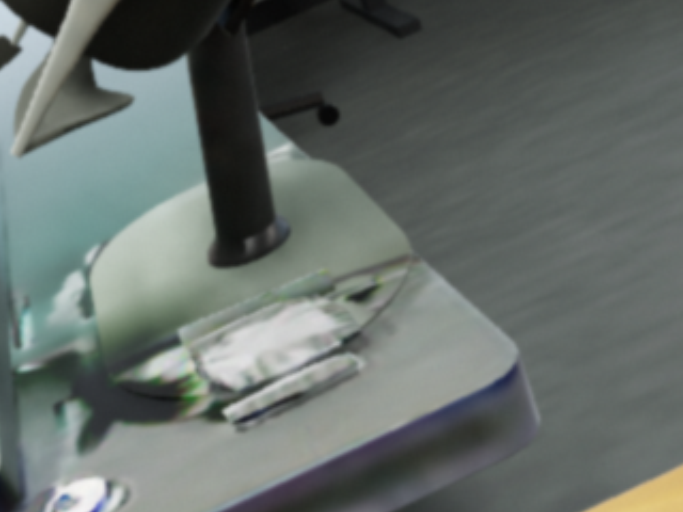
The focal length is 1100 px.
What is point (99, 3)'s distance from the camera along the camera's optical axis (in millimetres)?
286

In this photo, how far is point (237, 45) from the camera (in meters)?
0.38

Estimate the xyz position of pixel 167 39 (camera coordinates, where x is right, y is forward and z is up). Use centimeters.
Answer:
(-4.9, 30.8, 6.0)

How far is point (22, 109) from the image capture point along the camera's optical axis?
1.000 ft

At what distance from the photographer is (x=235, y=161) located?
38.9 centimetres

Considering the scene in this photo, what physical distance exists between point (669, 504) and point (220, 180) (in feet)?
0.92

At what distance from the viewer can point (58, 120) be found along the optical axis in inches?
11.79

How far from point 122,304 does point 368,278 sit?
0.10 metres

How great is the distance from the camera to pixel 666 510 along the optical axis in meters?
0.13

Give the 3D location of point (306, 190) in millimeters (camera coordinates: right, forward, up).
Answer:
(-14, 441, 26)

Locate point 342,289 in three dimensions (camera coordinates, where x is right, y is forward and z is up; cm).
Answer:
(0.0, 35.8, -1.1)

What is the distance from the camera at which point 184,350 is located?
356 mm

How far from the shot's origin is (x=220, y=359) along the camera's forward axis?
1.067 ft

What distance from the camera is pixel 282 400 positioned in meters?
0.31
